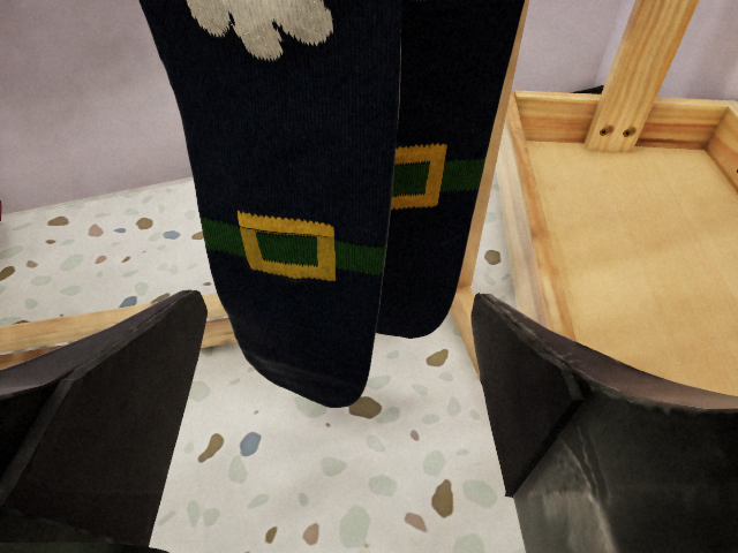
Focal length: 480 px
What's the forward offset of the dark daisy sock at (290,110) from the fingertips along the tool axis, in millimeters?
35 millimeters
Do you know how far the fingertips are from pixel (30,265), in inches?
14.2 inches
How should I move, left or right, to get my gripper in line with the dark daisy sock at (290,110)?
Left
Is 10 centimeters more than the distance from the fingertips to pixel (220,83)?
Yep
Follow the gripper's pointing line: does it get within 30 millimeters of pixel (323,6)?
Nope
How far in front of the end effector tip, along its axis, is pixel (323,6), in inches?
1.3 inches
